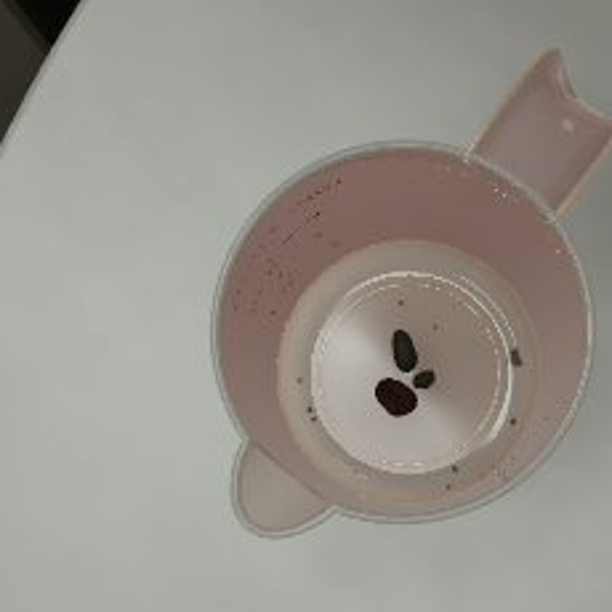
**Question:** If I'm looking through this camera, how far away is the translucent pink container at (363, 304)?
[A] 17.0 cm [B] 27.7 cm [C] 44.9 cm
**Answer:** C

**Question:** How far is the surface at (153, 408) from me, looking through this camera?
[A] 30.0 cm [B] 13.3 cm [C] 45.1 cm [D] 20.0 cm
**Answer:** C

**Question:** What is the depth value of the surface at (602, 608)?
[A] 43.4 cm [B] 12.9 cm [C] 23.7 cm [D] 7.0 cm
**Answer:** A

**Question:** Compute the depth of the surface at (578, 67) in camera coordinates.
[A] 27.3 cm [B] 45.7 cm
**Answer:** B

